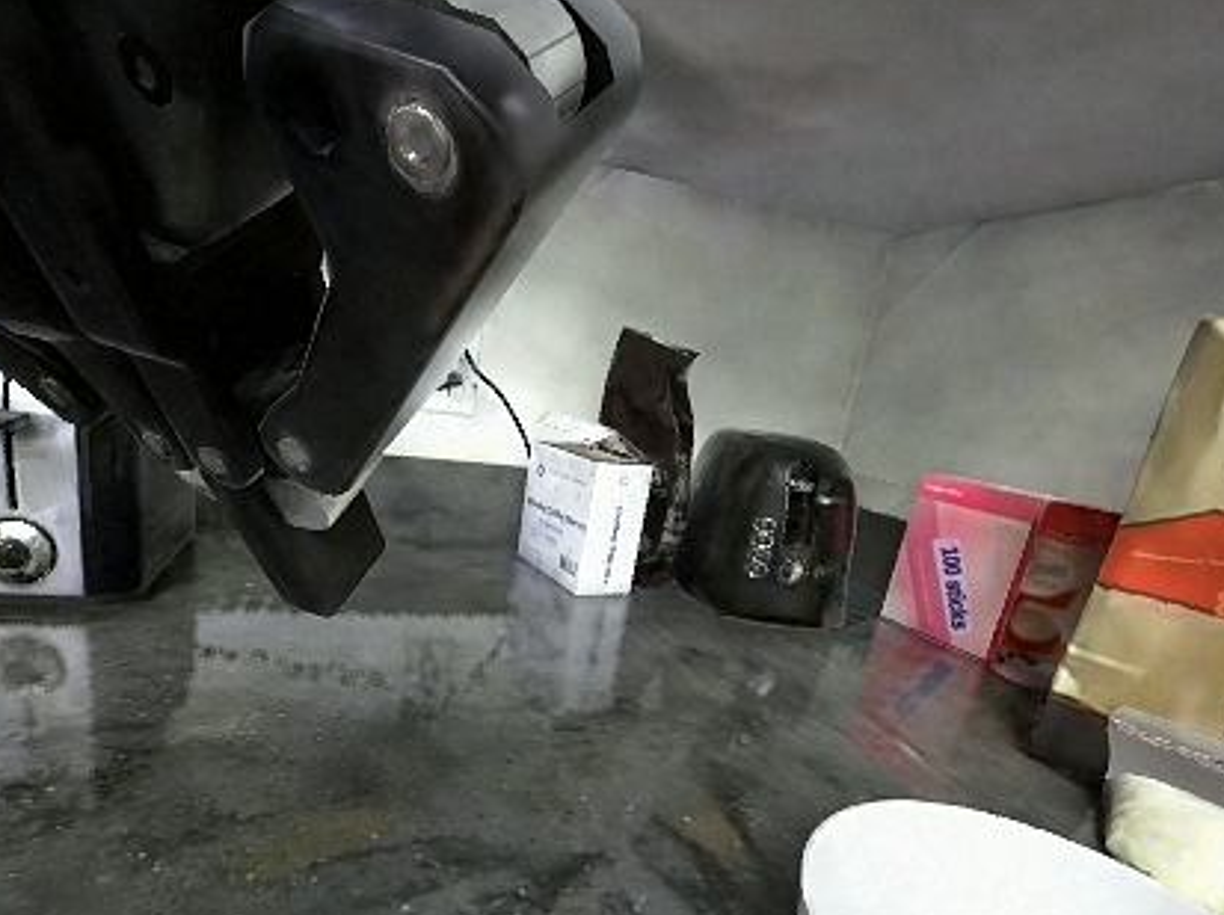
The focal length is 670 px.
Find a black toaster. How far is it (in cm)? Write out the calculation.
Location: (769, 543)
Endpoints: (756, 621), (781, 432)
Size in pixels = √((781 - 756)² + (621 - 432)²) = 191 px
Actual size ≈ 20.8 cm
Depth = focal length · actual size / size in pixels = 670 · 20.8 / 191 = 73.0 cm
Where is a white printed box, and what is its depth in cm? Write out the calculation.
Location: (591, 507)
Endpoints: (564, 585), (599, 423)
Size in pixels = √((599 - 564)² + (585 - 423)²) = 166 px
Actual size ≈ 17.6 cm
Depth = focal length · actual size / size in pixels = 670 · 17.6 / 166 = 71.0 cm
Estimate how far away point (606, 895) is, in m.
0.304
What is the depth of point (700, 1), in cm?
42.2
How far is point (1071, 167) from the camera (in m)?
0.600
